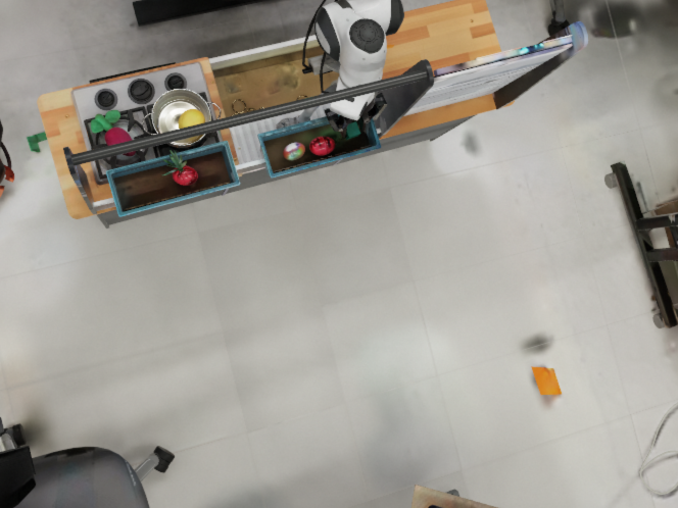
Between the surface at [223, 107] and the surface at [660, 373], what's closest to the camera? the surface at [223, 107]
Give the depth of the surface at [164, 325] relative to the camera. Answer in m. 2.64 m
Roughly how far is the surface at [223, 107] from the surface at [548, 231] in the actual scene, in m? 1.21 m
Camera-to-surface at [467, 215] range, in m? 2.83 m
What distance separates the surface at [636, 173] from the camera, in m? 2.95 m
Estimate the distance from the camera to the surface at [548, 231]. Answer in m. 2.88 m
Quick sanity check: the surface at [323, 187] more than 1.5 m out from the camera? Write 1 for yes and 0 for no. 1
